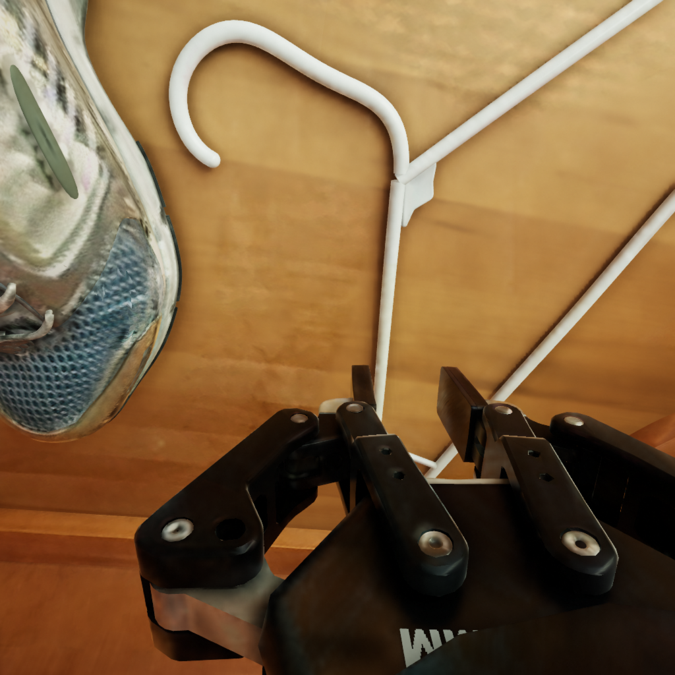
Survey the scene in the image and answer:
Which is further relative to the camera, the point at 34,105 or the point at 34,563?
the point at 34,563

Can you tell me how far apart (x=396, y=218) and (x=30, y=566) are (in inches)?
14.27

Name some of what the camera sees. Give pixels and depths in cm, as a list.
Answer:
- white clothes hanger (418, 184): 19.1 cm

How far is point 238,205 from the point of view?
0.650 feet

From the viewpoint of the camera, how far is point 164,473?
0.959 feet

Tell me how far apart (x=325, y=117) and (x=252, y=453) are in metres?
0.15

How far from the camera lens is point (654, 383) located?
26.9cm

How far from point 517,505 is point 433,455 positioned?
0.699ft

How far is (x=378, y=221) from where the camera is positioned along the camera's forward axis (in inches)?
8.08

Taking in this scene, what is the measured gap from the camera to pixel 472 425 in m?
0.14

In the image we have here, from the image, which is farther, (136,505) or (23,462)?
(136,505)

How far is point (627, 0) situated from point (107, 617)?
1.476 ft

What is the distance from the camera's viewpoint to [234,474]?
0.307 ft

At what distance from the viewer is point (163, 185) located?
0.19 m

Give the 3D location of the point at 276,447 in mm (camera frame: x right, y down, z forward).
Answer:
(-16, 28, 105)

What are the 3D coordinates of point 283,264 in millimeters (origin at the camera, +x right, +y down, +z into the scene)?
(-28, -38, 215)

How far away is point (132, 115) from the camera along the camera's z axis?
0.579 feet

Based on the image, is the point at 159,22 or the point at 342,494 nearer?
the point at 342,494
